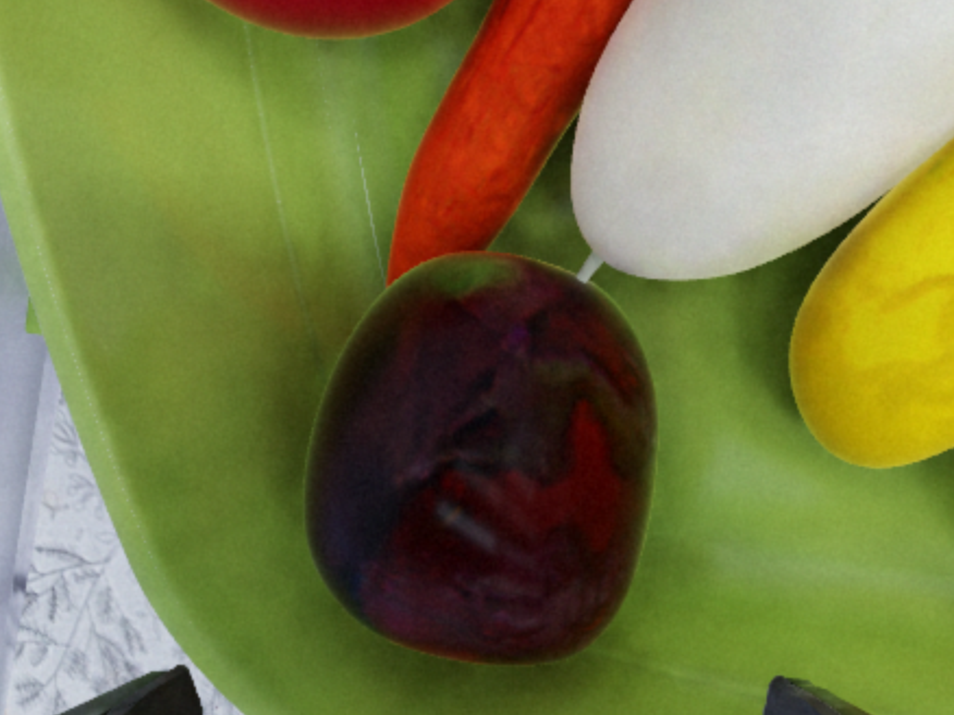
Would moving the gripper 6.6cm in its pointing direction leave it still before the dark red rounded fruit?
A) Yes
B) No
B
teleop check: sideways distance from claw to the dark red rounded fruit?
1.0cm to the right
